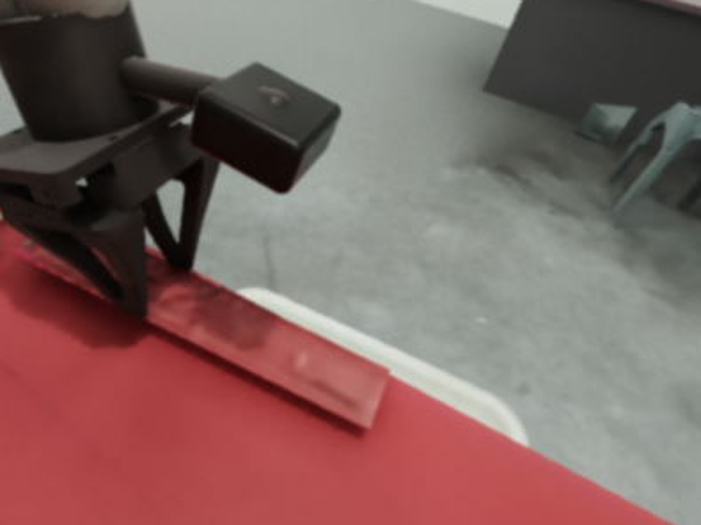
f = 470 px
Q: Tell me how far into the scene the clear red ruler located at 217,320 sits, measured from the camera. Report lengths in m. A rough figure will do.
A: 0.25 m
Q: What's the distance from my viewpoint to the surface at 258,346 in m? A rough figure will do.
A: 0.25 m
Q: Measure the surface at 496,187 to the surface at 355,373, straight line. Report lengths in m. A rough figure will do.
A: 1.79 m
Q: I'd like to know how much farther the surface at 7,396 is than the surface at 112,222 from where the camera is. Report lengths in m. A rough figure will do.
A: 0.03 m
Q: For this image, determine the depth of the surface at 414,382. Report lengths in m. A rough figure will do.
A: 0.78 m
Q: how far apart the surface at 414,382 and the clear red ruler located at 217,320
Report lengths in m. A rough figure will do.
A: 0.58 m
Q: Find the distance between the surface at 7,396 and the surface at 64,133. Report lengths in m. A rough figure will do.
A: 0.13 m
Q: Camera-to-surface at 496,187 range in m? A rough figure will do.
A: 1.91 m
